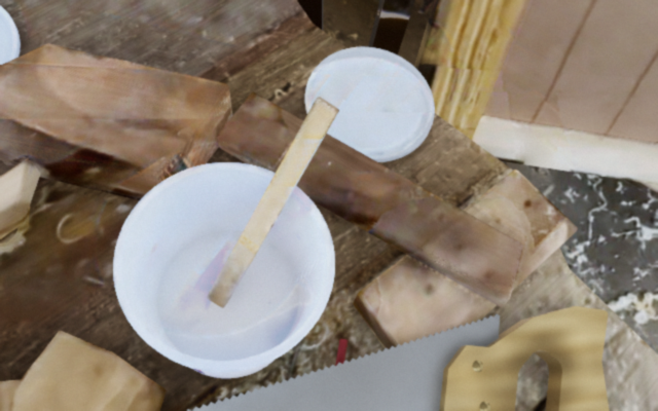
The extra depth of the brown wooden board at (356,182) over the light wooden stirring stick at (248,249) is 6.6 cm.
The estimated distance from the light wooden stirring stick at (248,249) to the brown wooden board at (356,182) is 10.6 cm.
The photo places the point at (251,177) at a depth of 38.1 cm.
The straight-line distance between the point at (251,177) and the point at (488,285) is 17.9 cm.
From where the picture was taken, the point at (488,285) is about 42.7 cm away.
